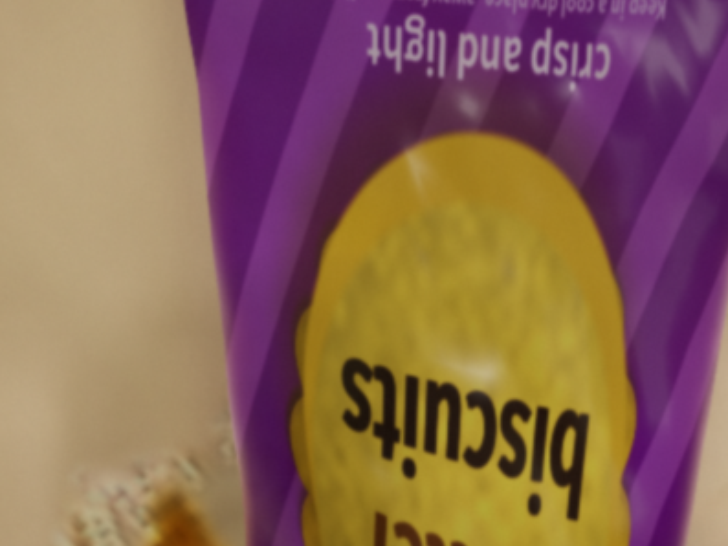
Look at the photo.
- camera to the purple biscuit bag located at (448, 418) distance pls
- 3.9 in.
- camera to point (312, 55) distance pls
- 3.8 in.
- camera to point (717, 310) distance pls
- 4.0 in.
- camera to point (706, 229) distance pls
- 3.9 in.
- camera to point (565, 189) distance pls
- 3.8 in.
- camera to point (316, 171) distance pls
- 3.9 in.
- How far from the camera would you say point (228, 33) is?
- 4.0 in.
